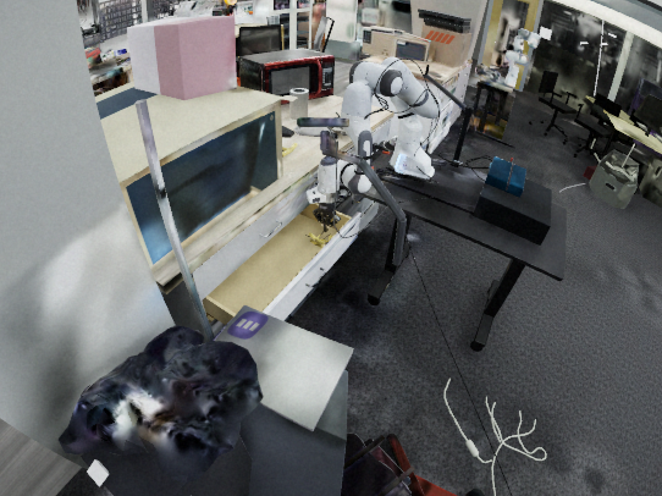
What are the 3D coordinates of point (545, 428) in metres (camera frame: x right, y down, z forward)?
(1.134, 0.940, 1.478)

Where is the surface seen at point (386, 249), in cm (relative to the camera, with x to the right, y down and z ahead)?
(37.7, 1.2, 240.3)

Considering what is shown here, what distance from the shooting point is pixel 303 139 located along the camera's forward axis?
1652mm

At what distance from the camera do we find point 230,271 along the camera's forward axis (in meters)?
1.236

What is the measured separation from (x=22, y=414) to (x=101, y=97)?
4.026ft

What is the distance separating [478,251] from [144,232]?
222.3cm

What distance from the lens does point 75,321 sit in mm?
710

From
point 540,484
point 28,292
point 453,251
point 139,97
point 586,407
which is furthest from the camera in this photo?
point 453,251

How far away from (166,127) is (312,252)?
0.799 m

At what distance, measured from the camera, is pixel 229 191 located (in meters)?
1.144

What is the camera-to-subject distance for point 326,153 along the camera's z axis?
1.160m

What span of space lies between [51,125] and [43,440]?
84.6 cm

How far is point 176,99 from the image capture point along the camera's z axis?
1144mm

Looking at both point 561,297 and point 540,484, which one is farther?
point 561,297

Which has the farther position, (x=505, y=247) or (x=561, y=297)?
(x=561, y=297)

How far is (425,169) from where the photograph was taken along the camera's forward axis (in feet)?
5.222

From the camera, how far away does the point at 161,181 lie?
766 mm
